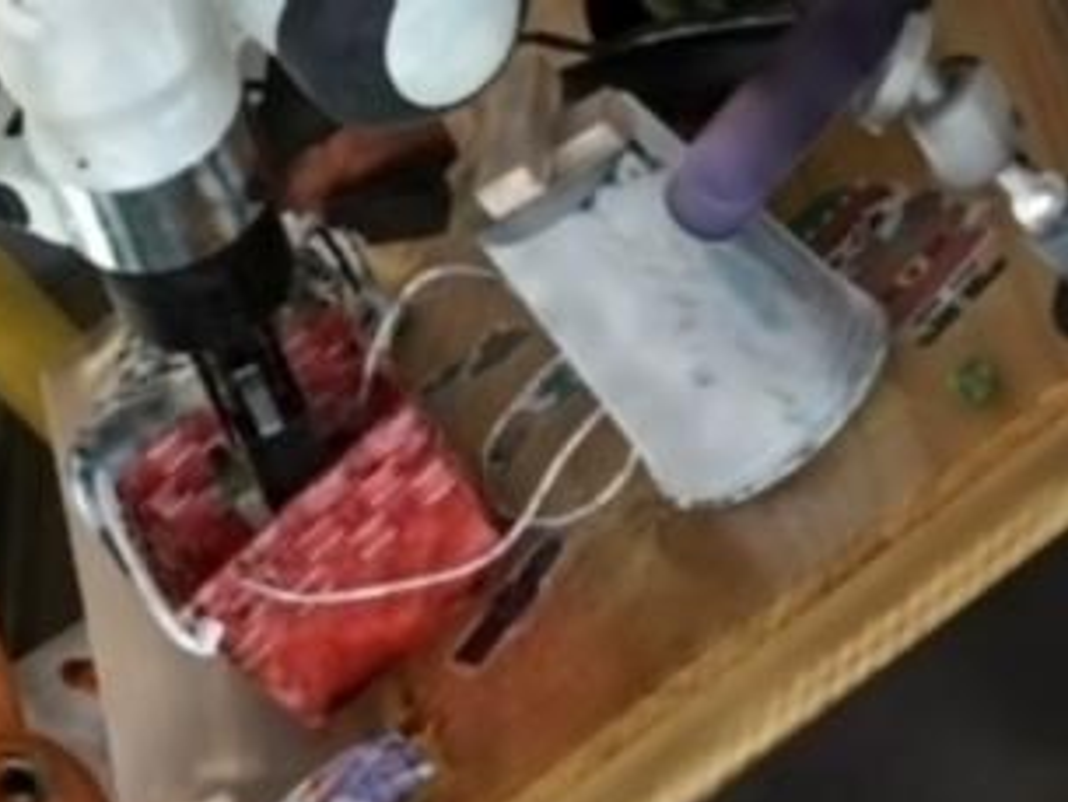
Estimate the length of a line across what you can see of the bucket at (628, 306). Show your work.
Actual size ≈ 14.7 cm
Edges: (555, 189), (820, 448)
Size in pixels = √((820 − 555)² + (448 − 189)²) = 371 px
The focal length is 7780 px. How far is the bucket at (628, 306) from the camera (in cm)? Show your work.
Distance = focal length × actual size / size in pixels = 7780 × 14.7 / 371 = 308.3 cm
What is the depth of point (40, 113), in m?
2.995
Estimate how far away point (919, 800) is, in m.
3.883
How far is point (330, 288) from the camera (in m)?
3.339
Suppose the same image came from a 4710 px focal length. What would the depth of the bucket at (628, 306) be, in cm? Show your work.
Distance = focal length × actual size / size in pixels = 4710 × 14.7 / 371 = 186.6 cm
